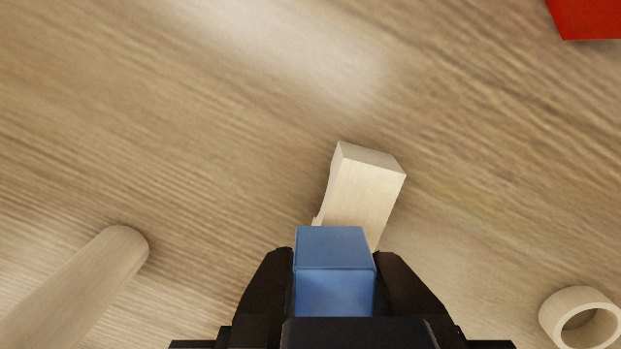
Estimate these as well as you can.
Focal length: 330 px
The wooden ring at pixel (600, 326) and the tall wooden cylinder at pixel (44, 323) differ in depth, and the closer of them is the tall wooden cylinder.
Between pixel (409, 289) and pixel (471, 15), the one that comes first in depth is pixel (409, 289).
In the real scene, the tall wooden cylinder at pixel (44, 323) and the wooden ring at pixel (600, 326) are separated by 29.7 centimetres, point to point.
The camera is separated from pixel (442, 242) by 19.3 centimetres.
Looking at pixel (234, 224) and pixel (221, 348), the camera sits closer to pixel (221, 348).
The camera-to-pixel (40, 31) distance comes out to 15.3 centimetres.
